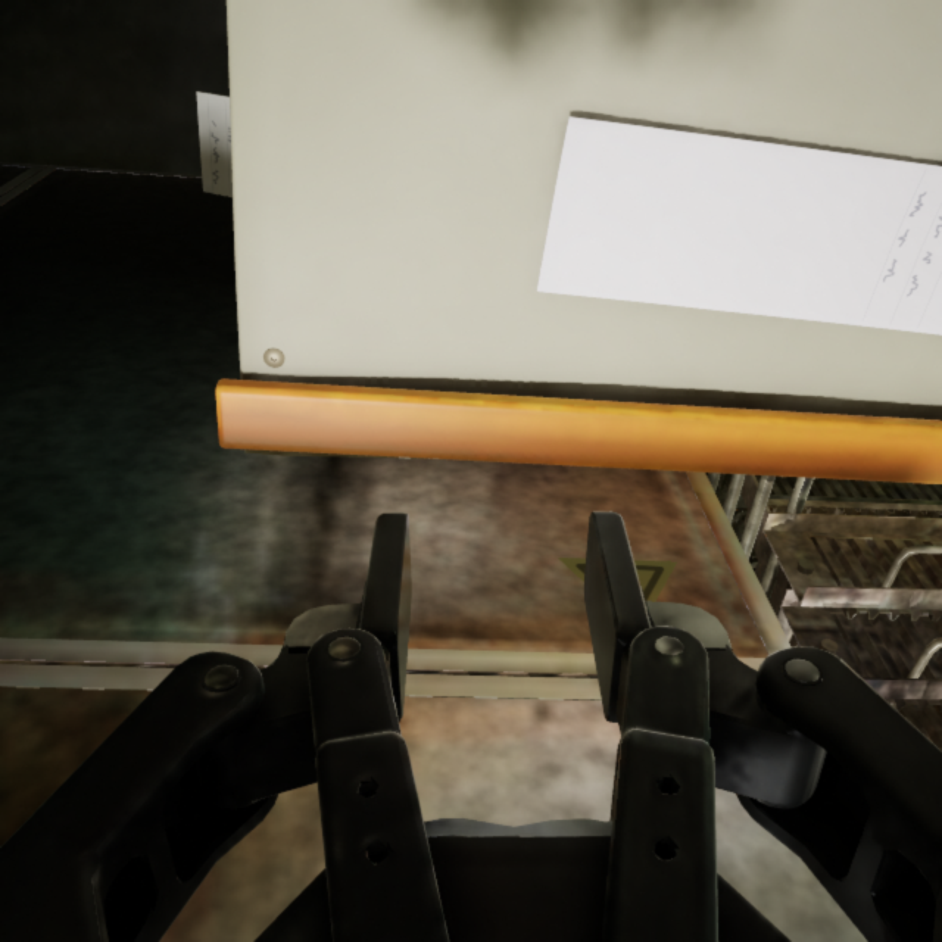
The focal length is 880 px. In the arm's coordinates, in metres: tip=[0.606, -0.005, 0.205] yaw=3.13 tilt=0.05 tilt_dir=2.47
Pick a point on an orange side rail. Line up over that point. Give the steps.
Orange side rail: at (267, 417)
Where the gripper would land: (464, 235)
Offset right in the image ≈ -0.086 m
Offset up in the image ≈ -0.073 m
Image right, in the arm's axes = (cos(yaw), sin(yaw)) = (cos(3.13), sin(3.13)) = (-1.000, 0.012)
Image up, in the arm's axes = (-sin(yaw), cos(yaw)) = (-0.012, -1.000)
Move = offset right × image right + offset up × image up = -0.086 × (-1.000, 0.012) + (-0.073) × (-0.012, -1.000) = (0.087, 0.072) m
Target = tip + move = (0.606, -0.005) + (0.087, 0.072) = (0.693, 0.067) m
Length of the move = √(0.087² + 0.072²) = 0.113 m
Lined up already (within 0.02 m)? 0.113 ≥ 0.02, so no
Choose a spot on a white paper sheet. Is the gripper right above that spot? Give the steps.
White paper sheet: at (688, 253)
Where the gripper would land: (464, 235)
Offset right in the image ≈ 0.093 m
Offset up in the image ≈ -0.009 m
Image right, in the arm's axes = (cos(yaw), sin(yaw)) = (cos(3.13), sin(3.13)) = (-1.000, 0.012)
Image up, in the arm's axes = (-sin(yaw), cos(yaw)) = (-0.012, -1.000)
Move = offset right × image right + offset up × image up = 0.093 × (-1.000, 0.012) + (-0.009) × (-0.012, -1.000) = (-0.093, 0.010) m
Target = tip + move = (0.606, -0.005) + (-0.093, 0.010) = (0.513, 0.005) m
Length of the move = √((-0.093)² + 0.010²) = 0.094 m
Lined up (within 0.02 m)? 0.094 ≥ 0.02, so no
